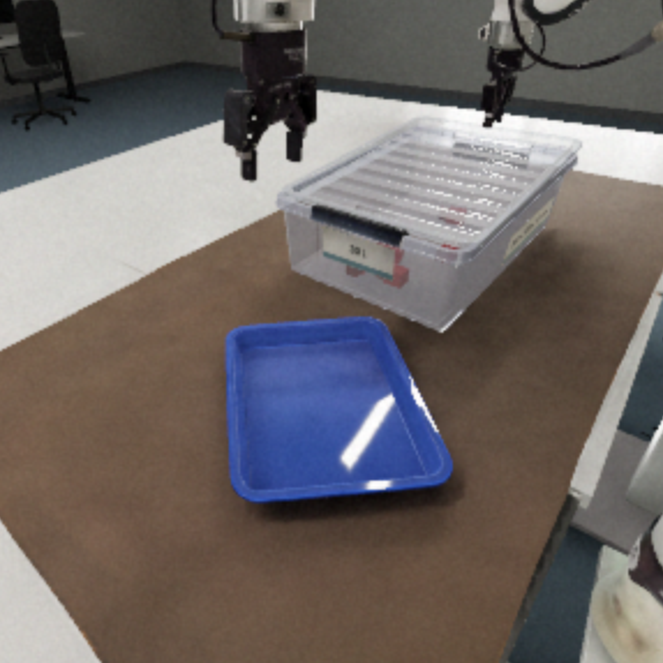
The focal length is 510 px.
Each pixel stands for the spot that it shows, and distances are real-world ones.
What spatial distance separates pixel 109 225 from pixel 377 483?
3.166 feet

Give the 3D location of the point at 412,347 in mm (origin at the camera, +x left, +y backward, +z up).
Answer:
(-117, -886, -14)

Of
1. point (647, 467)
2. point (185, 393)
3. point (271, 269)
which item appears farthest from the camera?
point (647, 467)

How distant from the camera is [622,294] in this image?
1044mm

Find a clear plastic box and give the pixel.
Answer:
(423, 280)

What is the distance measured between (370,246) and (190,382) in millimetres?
382

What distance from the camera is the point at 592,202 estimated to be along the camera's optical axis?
1.38 m

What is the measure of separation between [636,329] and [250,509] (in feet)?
2.37

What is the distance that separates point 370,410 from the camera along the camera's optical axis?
2.506 ft

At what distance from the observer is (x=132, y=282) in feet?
3.25

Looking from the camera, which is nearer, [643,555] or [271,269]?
[643,555]

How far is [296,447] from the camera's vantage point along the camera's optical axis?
700mm

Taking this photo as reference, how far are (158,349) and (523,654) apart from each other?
1.05 m

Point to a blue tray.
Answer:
[292,433]

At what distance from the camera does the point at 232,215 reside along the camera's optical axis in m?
1.27

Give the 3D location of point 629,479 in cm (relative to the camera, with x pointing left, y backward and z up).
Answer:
(-79.8, -164.5, -38.7)

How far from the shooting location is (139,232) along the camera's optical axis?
1.18m

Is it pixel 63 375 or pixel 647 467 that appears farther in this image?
pixel 647 467

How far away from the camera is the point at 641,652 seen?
2.024ft
